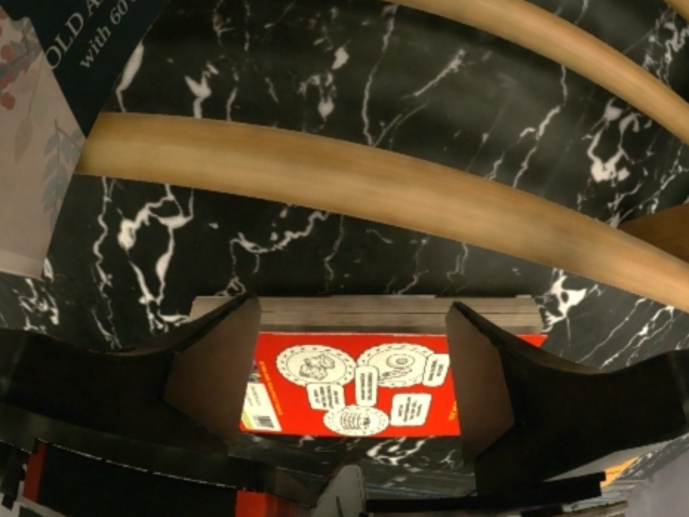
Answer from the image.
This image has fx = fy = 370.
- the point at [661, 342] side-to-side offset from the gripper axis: Right by 24.9 cm.
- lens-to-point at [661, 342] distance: 22.5 cm.
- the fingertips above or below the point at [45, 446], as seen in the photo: Above.
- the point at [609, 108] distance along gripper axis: 6.3 cm.
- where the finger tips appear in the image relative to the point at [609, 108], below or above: Below.
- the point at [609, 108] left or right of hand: Right.
